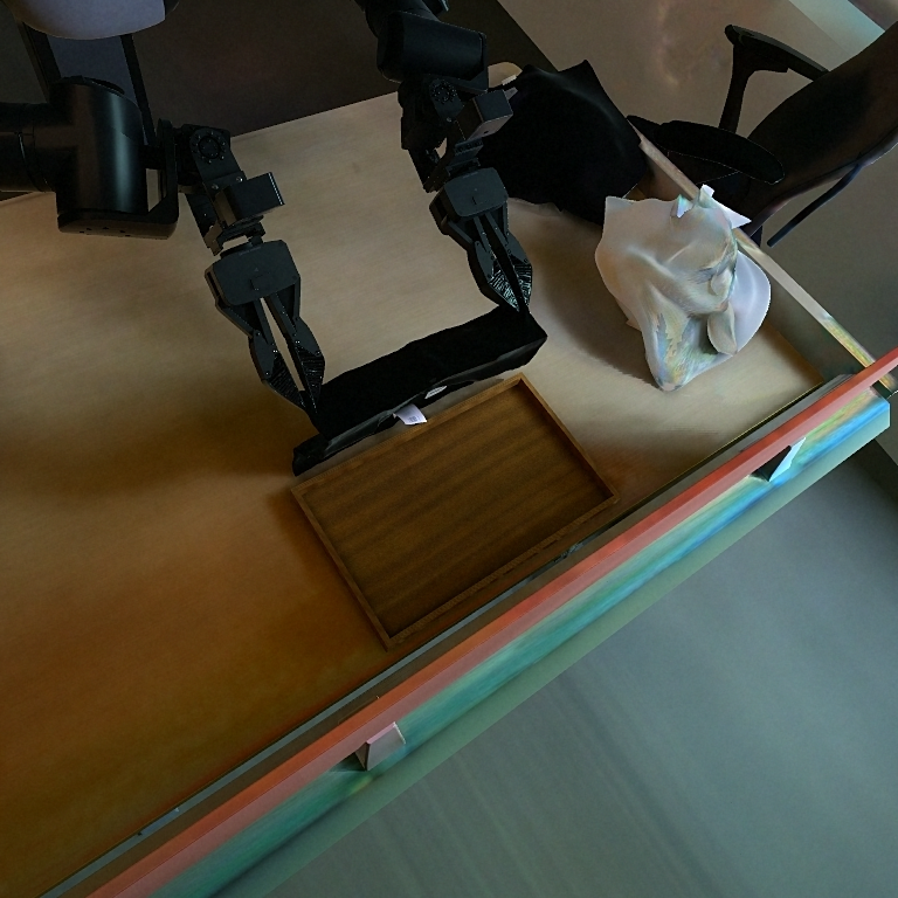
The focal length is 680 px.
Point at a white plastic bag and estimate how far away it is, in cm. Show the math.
Location: (706, 295)
Edges: (650, 198), (731, 356)
Apparent span = √((731 - 650)² + (356 - 198)²) = 178 px
Actual span ≈ 28.1 cm
Distance = focal length × actual span / apparent span = 680 × 28.1 / 178 = 107.3 cm
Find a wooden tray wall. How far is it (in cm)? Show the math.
Location: (327, 550)
Edges: (292, 489), (390, 649)
Apparent span = √((390 - 292)² + (649 - 489)²) = 188 px
Actual span ≈ 23.9 cm
Distance = focal length × actual span / apparent span = 680 × 23.9 / 188 = 86.4 cm
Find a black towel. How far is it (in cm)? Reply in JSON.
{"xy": [382, 387], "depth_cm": 77.1}
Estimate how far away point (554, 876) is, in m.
1.41
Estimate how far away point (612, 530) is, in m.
0.93
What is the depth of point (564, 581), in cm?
51.1
